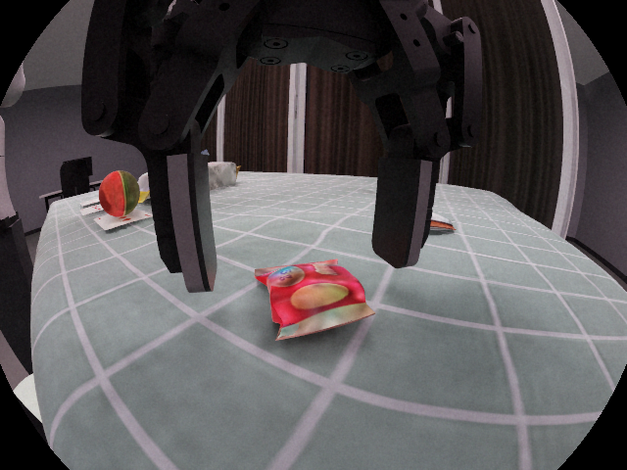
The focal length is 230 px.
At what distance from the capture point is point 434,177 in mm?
71

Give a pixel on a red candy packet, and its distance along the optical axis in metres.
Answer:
[302, 305], 0.063 metres

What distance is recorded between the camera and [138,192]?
19.3 centimetres

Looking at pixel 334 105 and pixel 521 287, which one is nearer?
pixel 521 287

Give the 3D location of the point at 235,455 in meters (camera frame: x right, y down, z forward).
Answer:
(-0.014, 0.041, 0.027)

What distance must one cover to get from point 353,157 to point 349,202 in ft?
1.671

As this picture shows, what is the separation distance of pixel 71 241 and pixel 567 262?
0.405m

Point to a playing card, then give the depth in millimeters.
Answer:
[136, 215], 192 millimeters

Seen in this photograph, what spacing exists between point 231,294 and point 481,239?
0.568 ft

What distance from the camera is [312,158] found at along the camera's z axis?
0.746 metres

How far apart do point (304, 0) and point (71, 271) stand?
0.160m

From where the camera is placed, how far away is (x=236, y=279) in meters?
0.094

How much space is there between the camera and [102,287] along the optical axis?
7.3cm

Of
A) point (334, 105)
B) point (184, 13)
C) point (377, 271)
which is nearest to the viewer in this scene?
point (377, 271)

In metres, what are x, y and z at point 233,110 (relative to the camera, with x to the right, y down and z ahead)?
(-0.363, -0.568, 0.916)

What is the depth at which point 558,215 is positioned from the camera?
232mm

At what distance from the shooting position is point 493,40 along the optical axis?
0.297 meters

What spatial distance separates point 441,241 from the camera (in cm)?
14.2

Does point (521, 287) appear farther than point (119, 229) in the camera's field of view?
No
